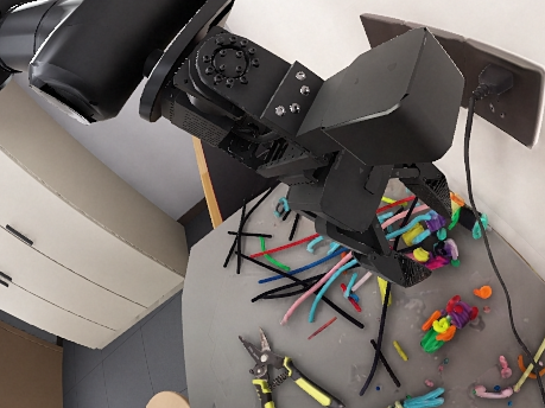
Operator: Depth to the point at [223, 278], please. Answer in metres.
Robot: 0.529
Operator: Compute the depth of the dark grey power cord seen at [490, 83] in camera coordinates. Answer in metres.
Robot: 0.166
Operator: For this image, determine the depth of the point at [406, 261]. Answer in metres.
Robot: 0.226
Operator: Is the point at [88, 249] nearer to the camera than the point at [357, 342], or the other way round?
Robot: point at [357, 342]
